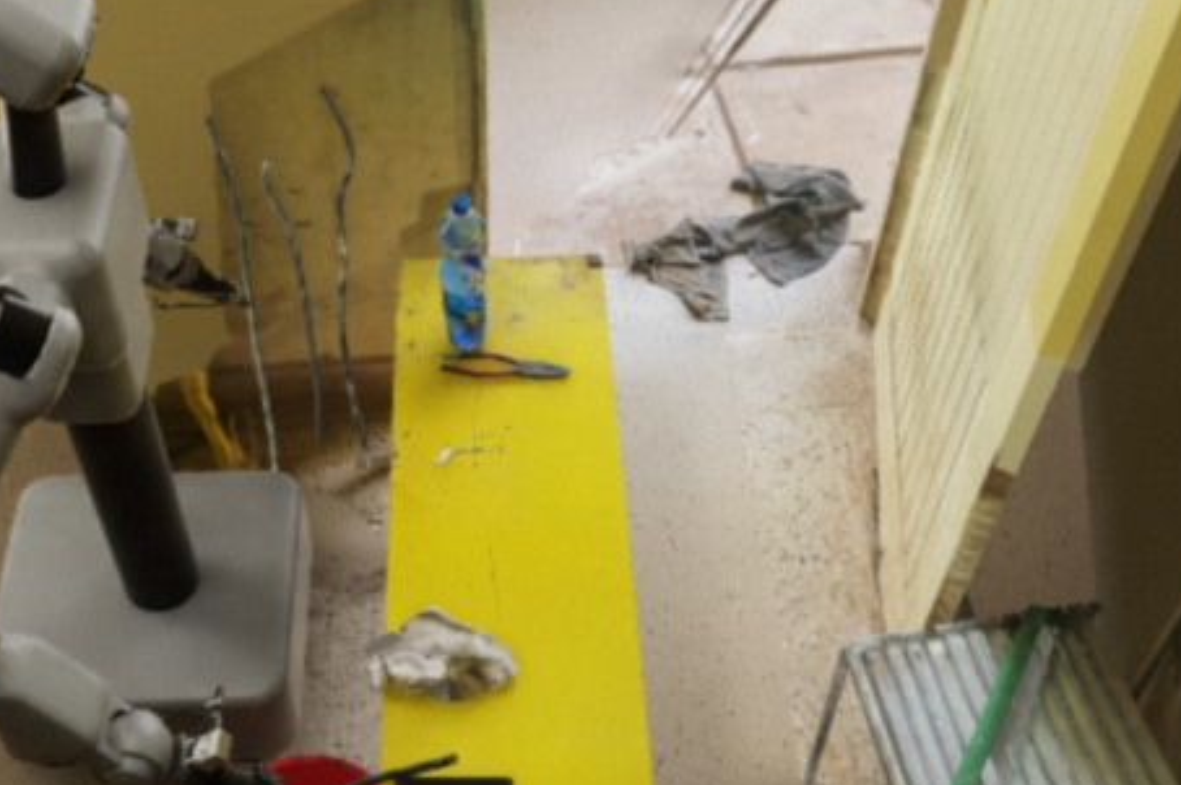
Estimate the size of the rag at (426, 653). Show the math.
Physical size ≈ 20.5 cm
Edges: (366, 653), (511, 653)
Size in pixels = 511 − 366 = 145 px
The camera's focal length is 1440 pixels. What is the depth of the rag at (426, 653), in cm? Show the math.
Depth = focal length × physical size ÷ size in pixels = 1440 × 20.5 ÷ 145 = 203.6 cm
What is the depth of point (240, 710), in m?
2.35
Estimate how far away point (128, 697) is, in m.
2.34
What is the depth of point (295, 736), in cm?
249.2
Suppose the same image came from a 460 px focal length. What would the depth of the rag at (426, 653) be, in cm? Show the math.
Depth = focal length × physical size ÷ size in pixels = 460 × 20.5 ÷ 145 = 65.0 cm
